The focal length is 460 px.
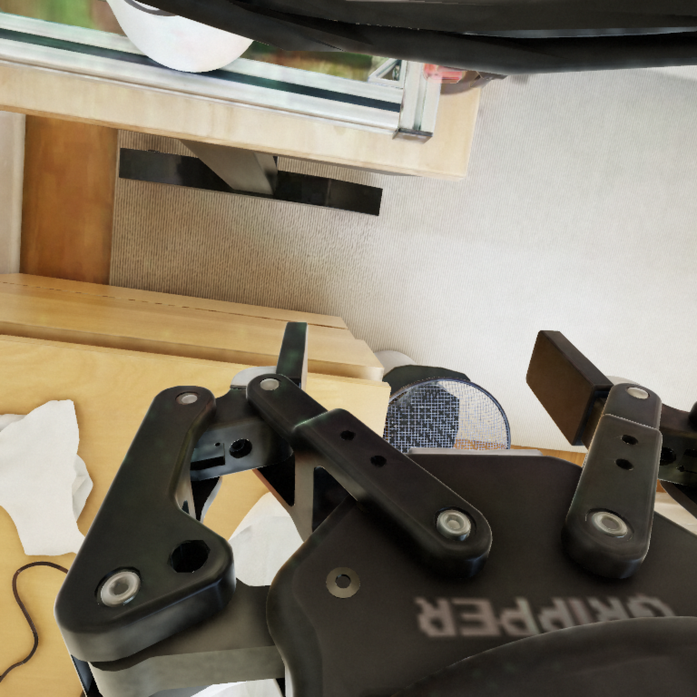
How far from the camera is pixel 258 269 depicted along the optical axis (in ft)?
4.046

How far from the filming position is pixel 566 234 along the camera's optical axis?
129.5cm

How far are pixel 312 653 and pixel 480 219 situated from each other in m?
1.319

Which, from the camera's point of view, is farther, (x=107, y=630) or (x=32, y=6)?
(x=32, y=6)

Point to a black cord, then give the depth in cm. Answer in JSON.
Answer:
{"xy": [11, 668], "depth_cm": 55.8}

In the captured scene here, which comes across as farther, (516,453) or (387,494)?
(516,453)

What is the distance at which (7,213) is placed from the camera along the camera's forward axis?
44.12 inches

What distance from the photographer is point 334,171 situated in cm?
120.4

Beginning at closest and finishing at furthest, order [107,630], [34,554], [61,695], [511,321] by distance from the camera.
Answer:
[107,630]
[34,554]
[61,695]
[511,321]

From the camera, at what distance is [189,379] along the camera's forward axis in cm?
51.4

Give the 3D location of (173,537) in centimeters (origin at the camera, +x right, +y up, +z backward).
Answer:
(-2.7, -3.0, -7.2)

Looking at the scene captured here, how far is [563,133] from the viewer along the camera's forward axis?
124.1 centimetres

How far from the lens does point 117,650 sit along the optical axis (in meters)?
0.063

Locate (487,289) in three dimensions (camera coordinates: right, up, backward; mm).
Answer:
(395, 166, -1304)

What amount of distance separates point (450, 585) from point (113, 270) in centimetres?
131.3

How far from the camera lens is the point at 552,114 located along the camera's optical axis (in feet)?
4.031

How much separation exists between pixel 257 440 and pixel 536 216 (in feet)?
4.408

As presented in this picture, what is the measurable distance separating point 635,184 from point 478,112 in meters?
0.494
